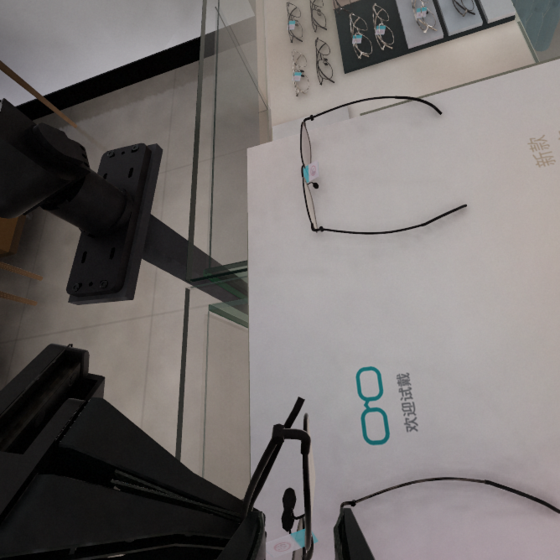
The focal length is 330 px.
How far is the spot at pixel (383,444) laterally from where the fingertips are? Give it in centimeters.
Right 5.2 centimeters.
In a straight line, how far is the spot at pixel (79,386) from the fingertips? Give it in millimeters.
117 millimeters.
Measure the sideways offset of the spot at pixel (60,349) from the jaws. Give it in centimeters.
Left 10.1 centimeters.
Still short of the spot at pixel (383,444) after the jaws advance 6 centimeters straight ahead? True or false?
True.
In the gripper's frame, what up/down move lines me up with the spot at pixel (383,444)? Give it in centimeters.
Down 7.1 centimeters.
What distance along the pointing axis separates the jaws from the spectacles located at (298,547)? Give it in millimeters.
22 millimeters.
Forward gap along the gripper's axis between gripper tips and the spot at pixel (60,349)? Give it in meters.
0.042 meters.
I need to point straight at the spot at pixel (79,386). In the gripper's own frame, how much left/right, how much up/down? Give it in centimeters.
Left 10.3 centimeters / up 2.3 centimeters.
